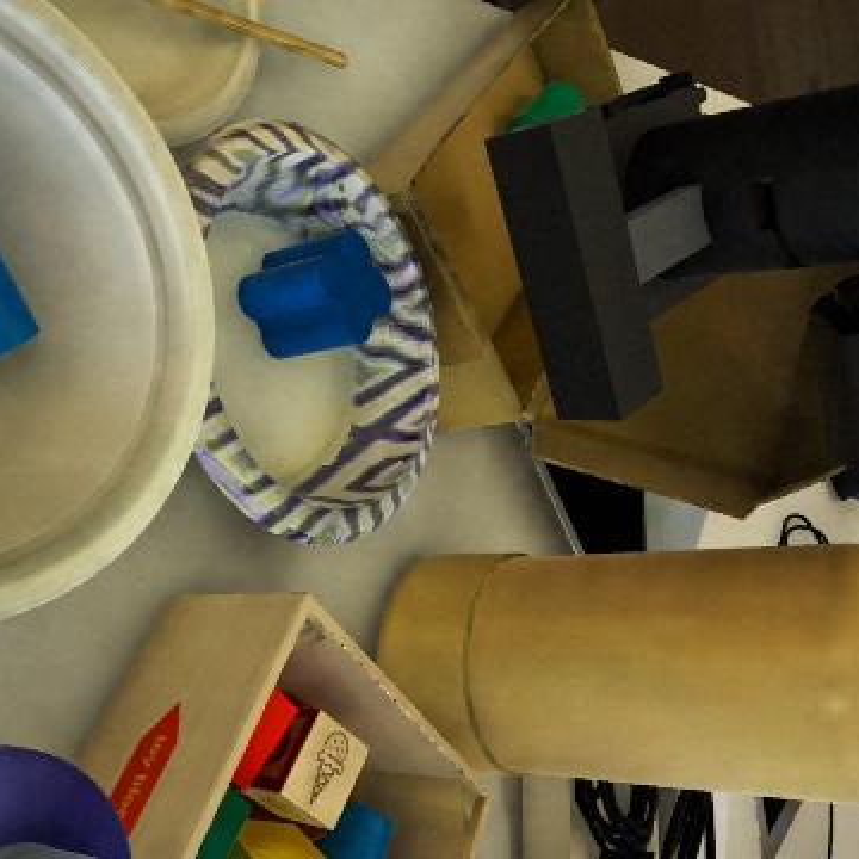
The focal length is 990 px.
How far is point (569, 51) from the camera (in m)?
0.597
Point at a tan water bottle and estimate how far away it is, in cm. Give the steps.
Pixel: (781, 623)
Edge pixels: (659, 551), (659, 786)
Size in pixels = 786 - 551 = 235 px
Real size ≈ 8.6 cm
Distance = focal length * real size / size in pixels = 990 * 8.6 / 235 = 36.2 cm
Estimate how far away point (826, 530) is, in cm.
112.7
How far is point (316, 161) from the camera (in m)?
0.363
